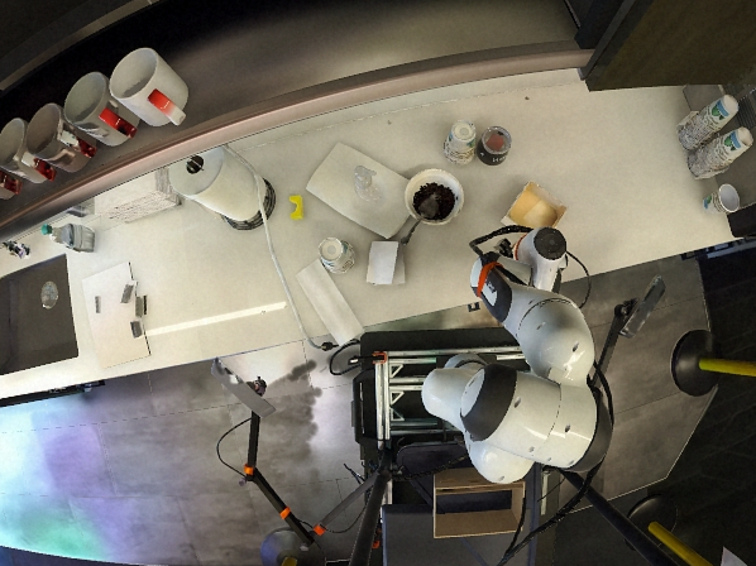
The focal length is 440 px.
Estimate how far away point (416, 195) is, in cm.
117.3
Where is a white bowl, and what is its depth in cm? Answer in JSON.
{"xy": [425, 178], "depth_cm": 115.9}
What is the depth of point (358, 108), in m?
1.166
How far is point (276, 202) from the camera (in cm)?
122.0
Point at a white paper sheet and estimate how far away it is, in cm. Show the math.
Position in the image: (340, 313)
Endpoints: (306, 267), (351, 338)
Size in pixels = sqrt((351 - 306)^2 + (338 - 267)^2) = 84 px
Real size: about 23.3 cm
Distance from the camera = focal length * real size / size in pixels = 440 * 23.3 / 84 = 122.0 cm
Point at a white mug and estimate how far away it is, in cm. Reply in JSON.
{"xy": [94, 102], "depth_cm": 51.7}
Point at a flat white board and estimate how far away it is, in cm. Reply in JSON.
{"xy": [101, 291], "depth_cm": 123.6}
